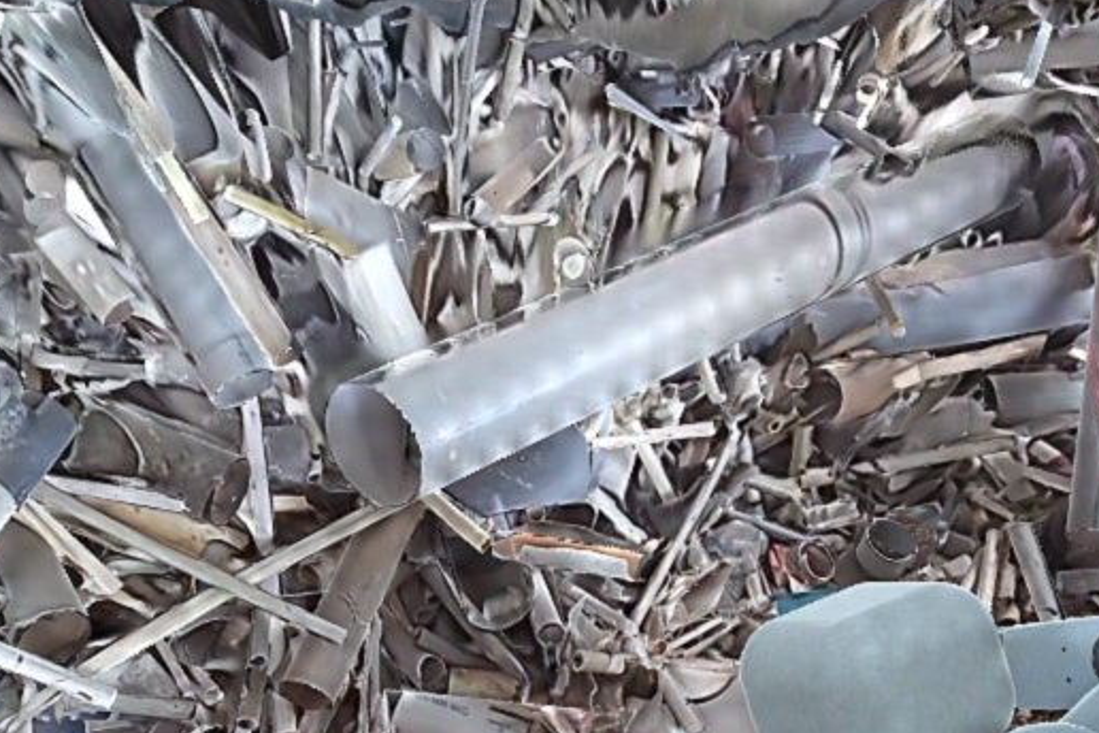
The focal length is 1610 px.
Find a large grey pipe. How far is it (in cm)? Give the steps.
Position in the image: (874, 212)
Opposite edges: (660, 249), (711, 355)
Apparent span = sqrt((711 - 660)^2 + (355 - 249)^2) = 118 px
Physical span ≈ 17.4 cm
Depth = focal length * physical span / apparent span = 1610 * 17.4 / 118 = 237.4 cm
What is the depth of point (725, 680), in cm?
225.2
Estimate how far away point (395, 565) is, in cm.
224.6
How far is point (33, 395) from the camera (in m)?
2.099
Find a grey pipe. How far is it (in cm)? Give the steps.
Position in the image: (137, 190)
Opposite edges: (90, 140), (251, 398)
Apparent span = sqrt((251 - 90)^2 + (398 - 140)^2) = 304 px
Physical span ≈ 42.0 cm
Depth = focal length * physical span / apparent span = 1610 * 42.0 / 304 = 222.4 cm
